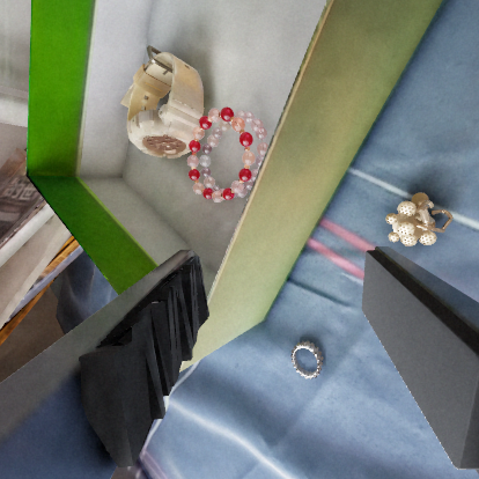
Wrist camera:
what's the forward distance to the cream wristwatch from the fingertips along the approach axis
Round it.
Answer:
Approximately 0.11 metres.
Do I correct left or right to get aligned with the cream wristwatch?
Answer:
Left, that's it.
State the lateral offset of the spot at (323, 471) with respect to the gripper tips. Round it.
Answer:
0.03 metres right, more or less.
Which direction and how far sideways to align the fingertips with the spot at (250, 464)? Round it.
Answer:
Something like 0.02 metres left.
What's the image-vertical offset of the cream wristwatch from the gripper's line in the wrist camera? Round it.
Answer:
0.05 metres up.
